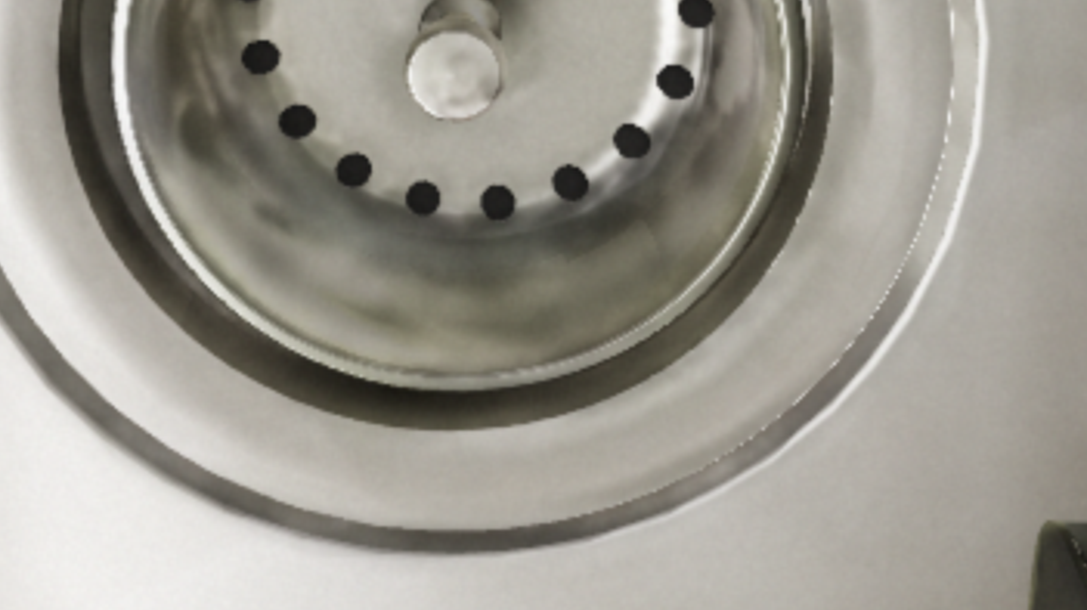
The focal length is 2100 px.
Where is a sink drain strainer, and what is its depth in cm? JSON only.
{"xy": [416, 165], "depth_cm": 26.6}
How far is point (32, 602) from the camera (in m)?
0.26
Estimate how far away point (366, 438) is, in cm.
24.9
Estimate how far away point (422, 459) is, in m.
0.25
